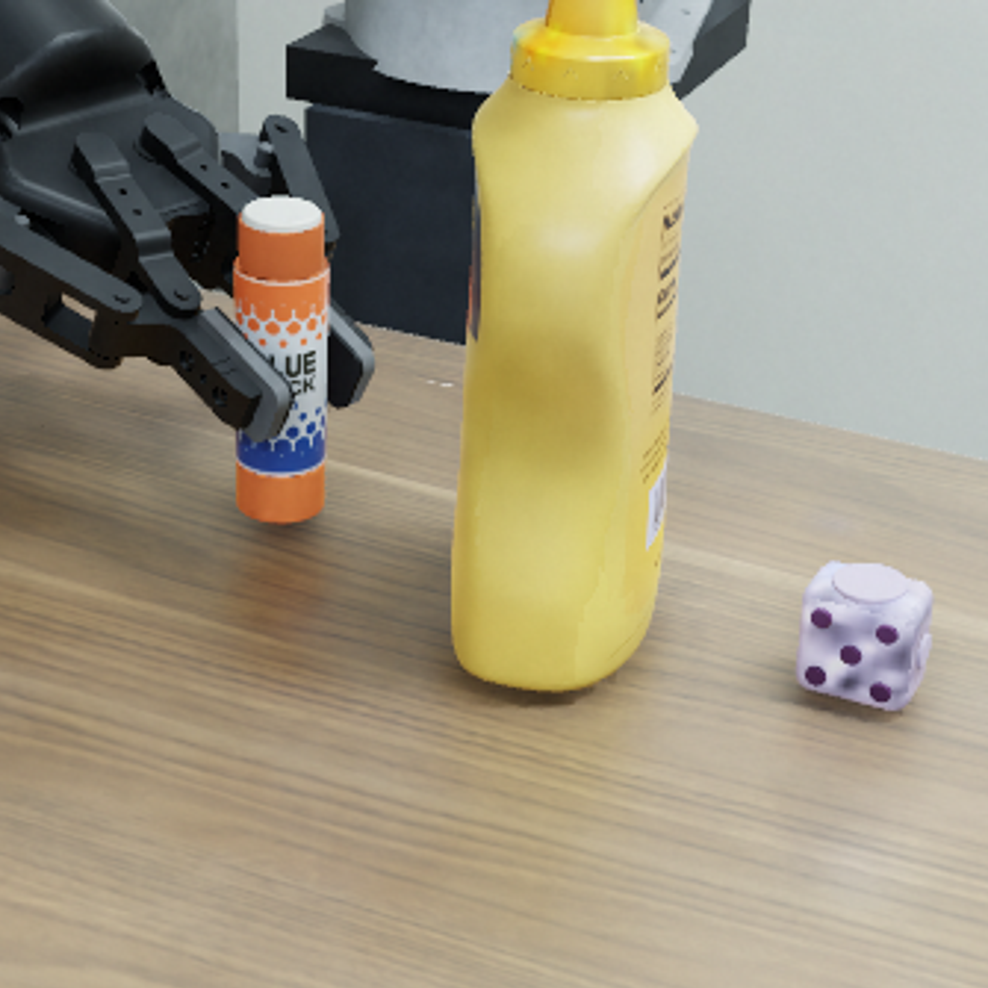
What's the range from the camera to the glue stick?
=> 0.661 m
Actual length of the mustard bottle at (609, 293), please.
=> 0.157 m
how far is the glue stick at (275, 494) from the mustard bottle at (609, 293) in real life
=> 0.154 m
